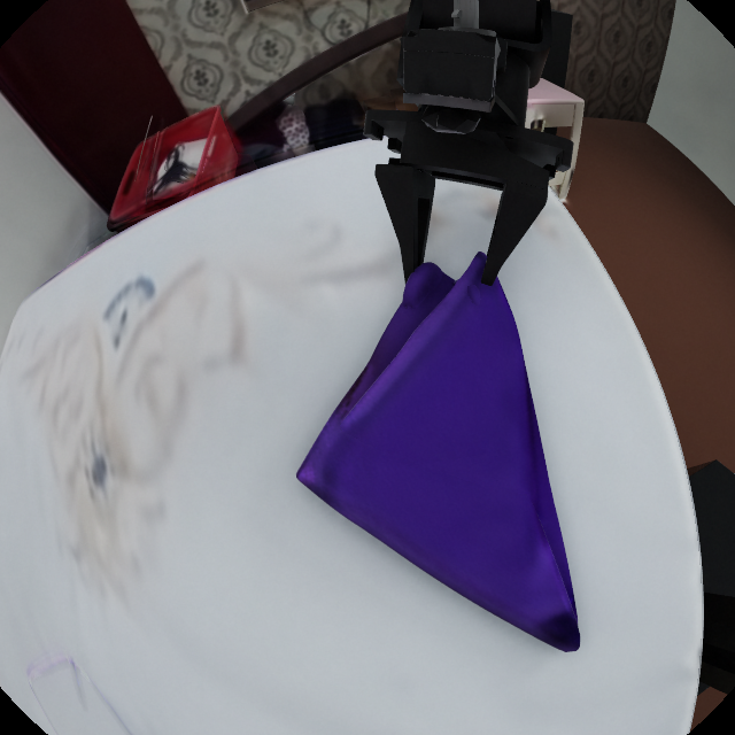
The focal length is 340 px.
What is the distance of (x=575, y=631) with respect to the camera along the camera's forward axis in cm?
10.5

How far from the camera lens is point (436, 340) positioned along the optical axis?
159 millimetres

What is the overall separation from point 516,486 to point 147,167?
160.2 cm

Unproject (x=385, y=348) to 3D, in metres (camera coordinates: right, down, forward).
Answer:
(0.009, -0.010, 0.173)

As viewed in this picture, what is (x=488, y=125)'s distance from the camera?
0.116m

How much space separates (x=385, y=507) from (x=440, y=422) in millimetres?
46

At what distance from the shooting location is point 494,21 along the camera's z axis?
0.305ft

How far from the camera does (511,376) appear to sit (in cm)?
15.3

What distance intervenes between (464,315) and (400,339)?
3.6 centimetres

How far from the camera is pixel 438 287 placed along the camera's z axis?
0.187m

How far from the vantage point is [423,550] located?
133mm

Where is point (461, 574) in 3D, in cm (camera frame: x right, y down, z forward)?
(4.2, 9.4, 12.8)

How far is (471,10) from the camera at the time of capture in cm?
5.3

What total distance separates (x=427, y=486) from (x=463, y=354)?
2.52 inches

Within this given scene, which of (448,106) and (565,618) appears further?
(565,618)

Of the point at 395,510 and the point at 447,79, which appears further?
the point at 395,510
